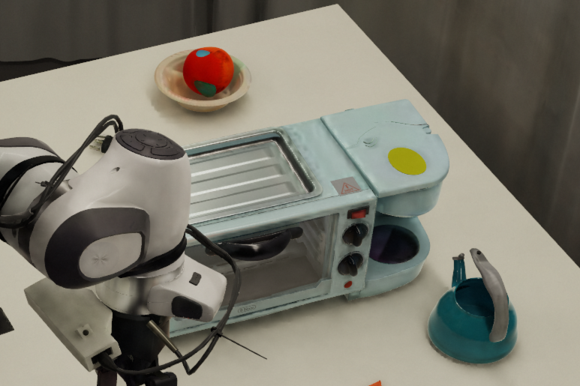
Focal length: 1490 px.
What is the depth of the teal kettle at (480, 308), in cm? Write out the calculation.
True span ~ 13.9 cm
Opposite edges: (460, 360), (496, 269)
Apparent span = sqrt((496 - 460)**2 + (360 - 269)**2) = 98 px
Distance = focal length * true span / apparent span = 1490 * 13.9 / 98 = 211.3 cm
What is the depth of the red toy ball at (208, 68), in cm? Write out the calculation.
True span ~ 8.2 cm
Opposite edges: (200, 94), (216, 47)
Apparent span = sqrt((216 - 200)**2 + (94 - 47)**2) = 50 px
Distance = focal length * true span / apparent span = 1490 * 8.2 / 50 = 244.4 cm
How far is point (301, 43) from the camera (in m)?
2.58
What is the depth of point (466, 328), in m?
2.02
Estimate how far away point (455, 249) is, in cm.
221.6
